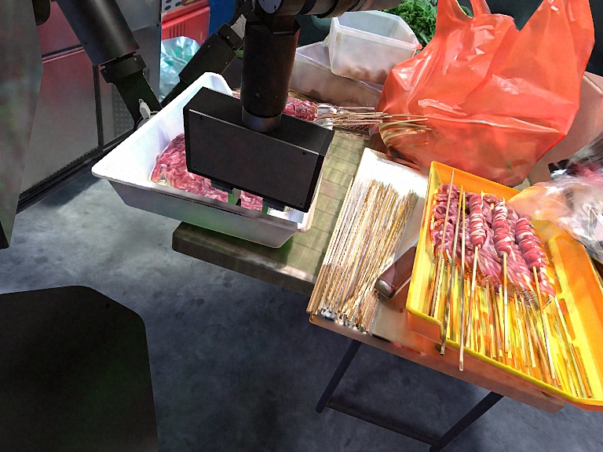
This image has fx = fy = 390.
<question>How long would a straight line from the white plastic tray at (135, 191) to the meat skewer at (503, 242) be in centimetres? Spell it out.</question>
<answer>forty-five centimetres</answer>
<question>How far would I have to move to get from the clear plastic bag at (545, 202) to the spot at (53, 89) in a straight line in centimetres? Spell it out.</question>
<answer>one hundred forty-one centimetres</answer>
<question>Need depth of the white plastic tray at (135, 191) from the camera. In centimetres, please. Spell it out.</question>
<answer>forty-seven centimetres</answer>
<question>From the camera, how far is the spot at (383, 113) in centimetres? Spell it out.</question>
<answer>seventy-one centimetres</answer>
